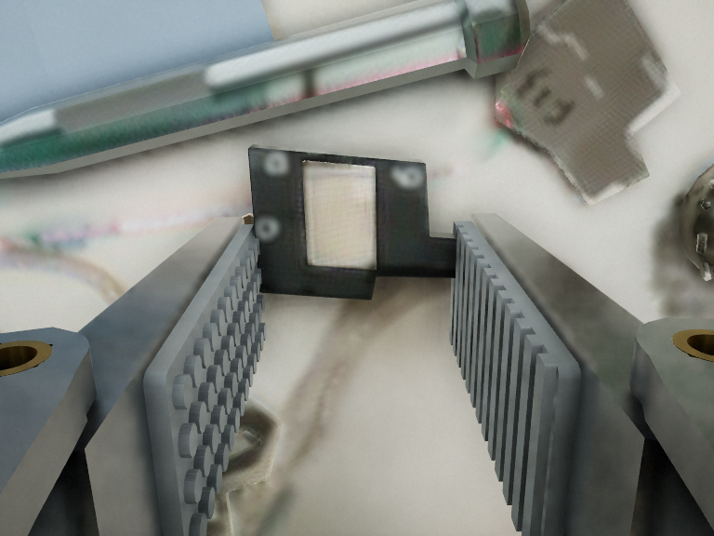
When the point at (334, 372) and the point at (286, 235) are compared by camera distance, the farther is the point at (334, 372).
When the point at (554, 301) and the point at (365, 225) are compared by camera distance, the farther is the point at (365, 225).
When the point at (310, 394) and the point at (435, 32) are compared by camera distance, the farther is the point at (310, 394).
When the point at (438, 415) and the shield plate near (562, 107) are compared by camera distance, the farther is the point at (438, 415).
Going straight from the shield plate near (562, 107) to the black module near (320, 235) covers 48 mm.
